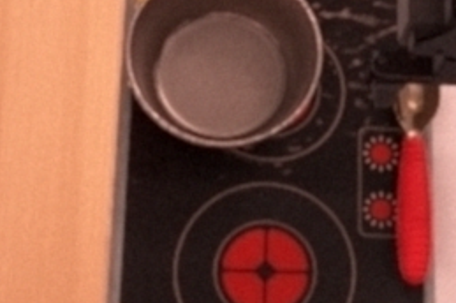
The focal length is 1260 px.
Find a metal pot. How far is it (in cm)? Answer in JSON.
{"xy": [203, 64], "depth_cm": 79.9}
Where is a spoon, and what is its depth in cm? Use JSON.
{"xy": [412, 235], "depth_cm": 77.2}
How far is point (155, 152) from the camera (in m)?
0.786
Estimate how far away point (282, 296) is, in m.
0.768
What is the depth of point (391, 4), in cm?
83.4
